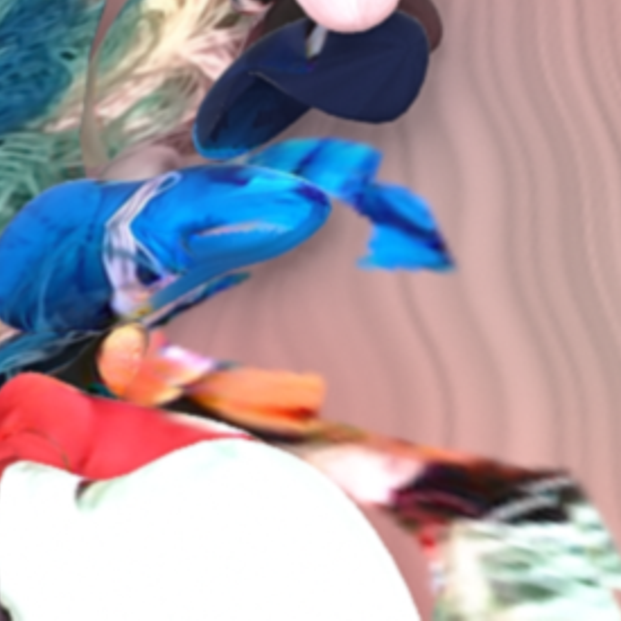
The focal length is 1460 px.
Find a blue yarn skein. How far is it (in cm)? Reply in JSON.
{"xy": [77, 265], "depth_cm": 62.1}
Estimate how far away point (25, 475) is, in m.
0.500
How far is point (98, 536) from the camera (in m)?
0.483
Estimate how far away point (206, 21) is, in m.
0.787
